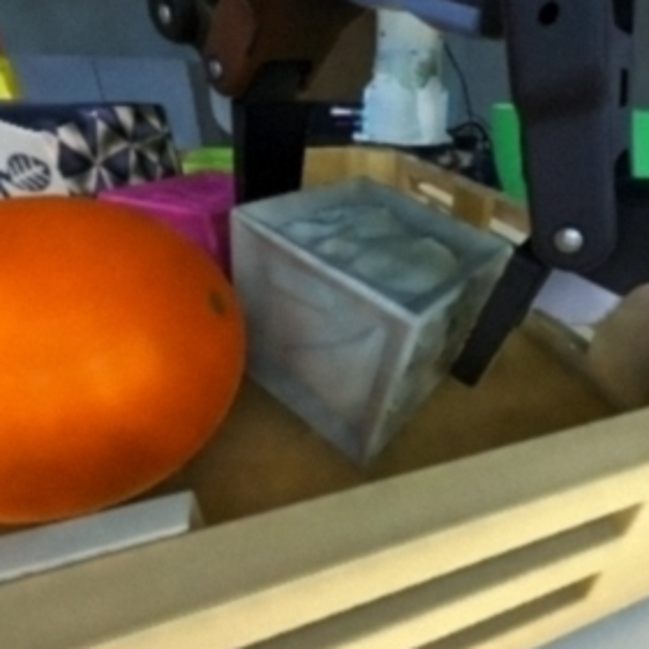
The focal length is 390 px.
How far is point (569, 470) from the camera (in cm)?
4.9
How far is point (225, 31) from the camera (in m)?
0.083
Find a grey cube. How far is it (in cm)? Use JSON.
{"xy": [349, 255], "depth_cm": 9.4}
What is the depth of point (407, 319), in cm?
7.3
